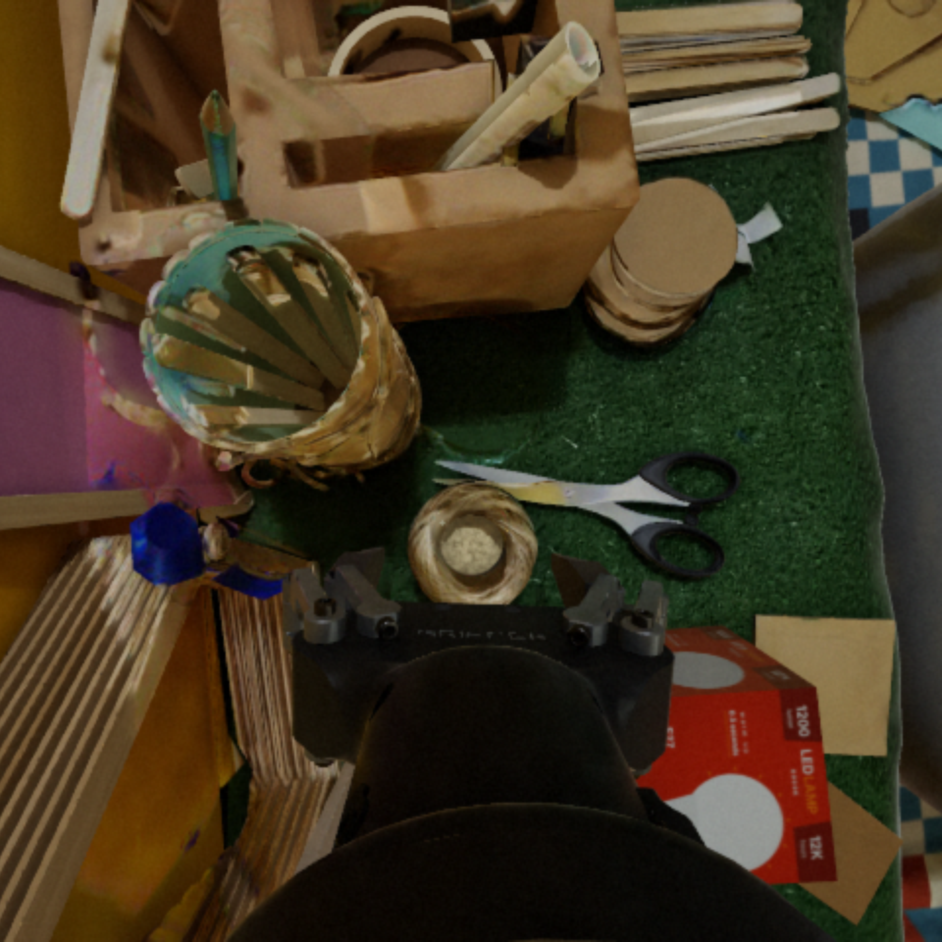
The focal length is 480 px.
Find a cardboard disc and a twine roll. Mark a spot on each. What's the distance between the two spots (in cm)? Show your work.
Cardboard disc: pixel (603, 279), depth ≈ 24.0 cm
Twine roll: pixel (460, 521), depth ≈ 25.3 cm
Offset in the image plane ≈ 14.2 cm
Depth offset = 25.3 − 24.0 = 1.3 cm
Straight-line distance = √(offset in the image plane² + depth offset²) = √(14.2² + 1.3²) = 14.3 cm
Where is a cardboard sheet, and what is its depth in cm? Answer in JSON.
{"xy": [935, 83], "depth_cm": 54.0}
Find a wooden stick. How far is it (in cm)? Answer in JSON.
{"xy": [191, 364], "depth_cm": 15.5}
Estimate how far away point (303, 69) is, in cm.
20.4
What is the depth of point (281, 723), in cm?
25.5
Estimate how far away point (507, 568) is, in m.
0.231
